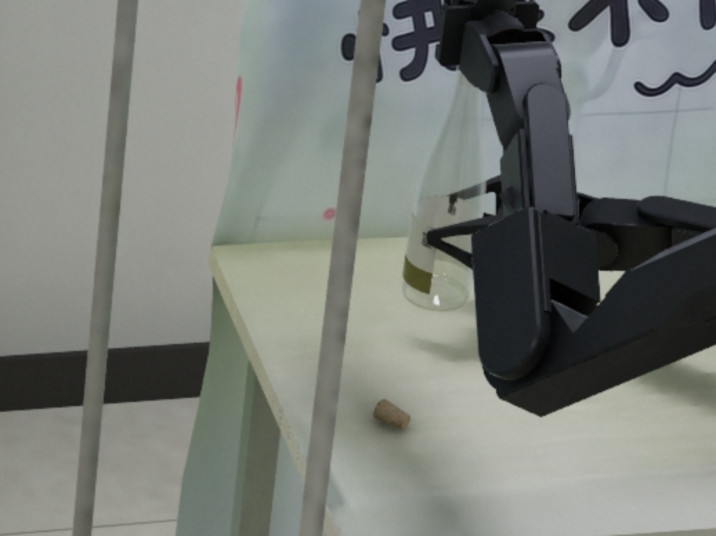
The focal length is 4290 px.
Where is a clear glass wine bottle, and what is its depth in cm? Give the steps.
Position in the image: (444, 165)
Edge pixels: (417, 183), (485, 194)
Size in pixels = √((485 − 417)² + (194 − 183)²) = 69 px
Physical size ≈ 7.2 cm
Distance = focal length × physical size ÷ size in pixels = 4290 × 7.2 ÷ 69 = 447.7 cm
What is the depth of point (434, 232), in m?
4.504
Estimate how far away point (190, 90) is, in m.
5.566
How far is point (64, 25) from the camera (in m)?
5.456
